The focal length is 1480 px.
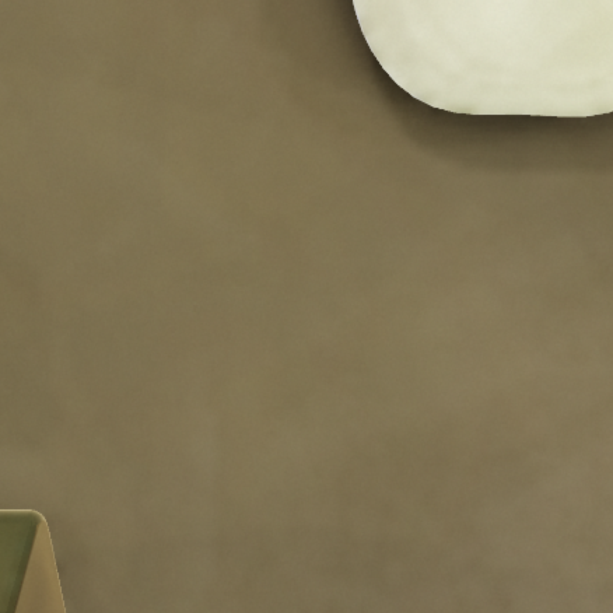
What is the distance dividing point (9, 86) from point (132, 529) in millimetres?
49

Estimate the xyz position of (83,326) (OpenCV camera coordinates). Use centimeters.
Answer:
(-1.9, 0.2, 13.3)

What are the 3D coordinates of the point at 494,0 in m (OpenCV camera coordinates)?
(0.013, -0.021, 0.102)

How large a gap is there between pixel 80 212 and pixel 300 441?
3.1 cm

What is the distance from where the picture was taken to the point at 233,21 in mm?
113

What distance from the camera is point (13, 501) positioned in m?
0.147

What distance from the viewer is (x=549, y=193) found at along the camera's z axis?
0.392 feet

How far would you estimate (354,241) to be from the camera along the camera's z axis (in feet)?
0.408

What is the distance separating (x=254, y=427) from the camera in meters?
0.138

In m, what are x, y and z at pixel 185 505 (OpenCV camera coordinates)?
(-0.011, 0.019, 0.145)

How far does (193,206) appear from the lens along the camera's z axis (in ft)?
0.405

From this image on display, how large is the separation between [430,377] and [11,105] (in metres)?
0.043

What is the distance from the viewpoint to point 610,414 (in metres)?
0.134

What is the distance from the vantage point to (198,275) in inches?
5.04

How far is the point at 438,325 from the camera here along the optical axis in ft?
0.423
